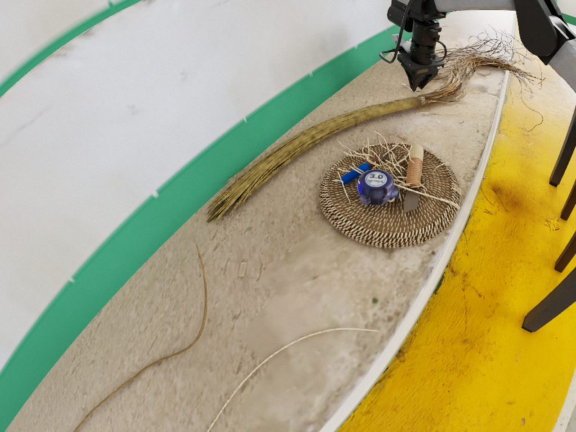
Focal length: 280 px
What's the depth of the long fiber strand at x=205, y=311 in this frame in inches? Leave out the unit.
12.4

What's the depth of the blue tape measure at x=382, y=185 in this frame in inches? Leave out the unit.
15.3

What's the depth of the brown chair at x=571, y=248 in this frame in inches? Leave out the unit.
18.8

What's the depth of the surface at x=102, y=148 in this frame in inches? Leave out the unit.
14.1

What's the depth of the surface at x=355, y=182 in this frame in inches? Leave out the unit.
17.8

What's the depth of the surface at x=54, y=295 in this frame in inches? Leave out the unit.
14.1

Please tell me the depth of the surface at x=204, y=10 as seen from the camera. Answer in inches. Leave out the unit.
14.8

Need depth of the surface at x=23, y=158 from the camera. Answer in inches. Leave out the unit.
10.4

